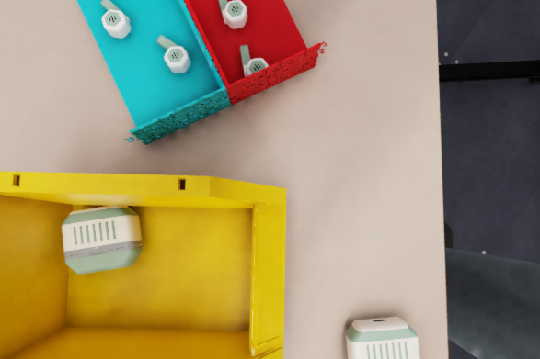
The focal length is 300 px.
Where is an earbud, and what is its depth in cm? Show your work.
Position in the image: (177, 54)
Edge pixels: (167, 38), (184, 72)
Span in the image = √((184 - 167)² + (72 - 38)²) = 38 px
Physical span ≈ 2.9 cm
Distance = focal length · physical span / span in the image = 300 · 2.9 / 38 = 22.9 cm
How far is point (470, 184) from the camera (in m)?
1.04
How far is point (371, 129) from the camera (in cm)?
23.0
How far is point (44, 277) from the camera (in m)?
0.20
